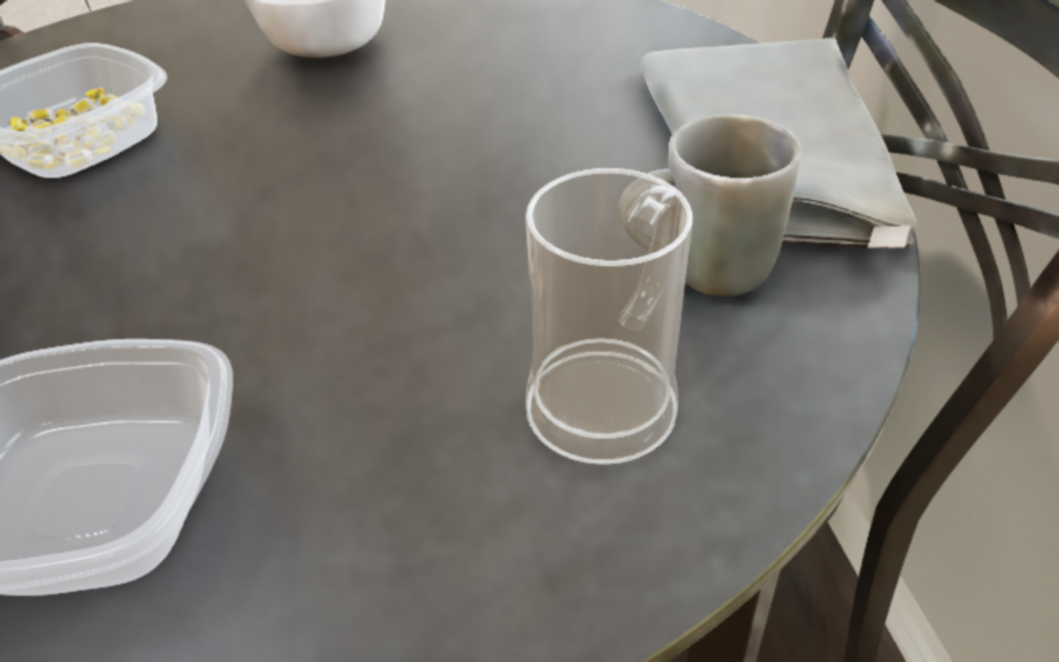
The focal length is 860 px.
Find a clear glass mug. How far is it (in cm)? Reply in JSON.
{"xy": [590, 279], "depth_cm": 43.3}
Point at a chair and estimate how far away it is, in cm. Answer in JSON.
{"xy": [928, 473], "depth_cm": 80.6}
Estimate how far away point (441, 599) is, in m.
0.464
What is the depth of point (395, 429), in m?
0.554
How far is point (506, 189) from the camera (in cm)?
75.2
